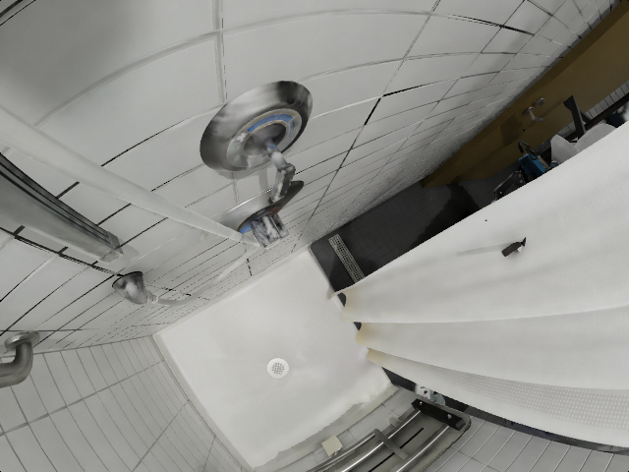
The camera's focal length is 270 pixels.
distance camera the point at (x=200, y=373)
Tell me briefly. I'd estimate 1.175 meters.
please estimate depth for the point at (x=217, y=93)
Tell me briefly. Depth: 0.184 meters.
Estimate the camera's range to the point at (x=256, y=278). Tell me briefly. Somewhere near 1.363 meters.
The point at (x=230, y=224) — depth? Tell me briefly. It's 0.428 meters away.
Can you measure the point at (x=317, y=141) to the point at (x=86, y=317)? Tell me briefly. They're about 0.553 meters apart.
Which object has the greater depth, the point at (x=86, y=317) or the point at (x=509, y=12)? Tell me briefly. Probably the point at (x=86, y=317).
Range to the point at (x=317, y=141)? Tell me briefly. 0.372 meters or so.
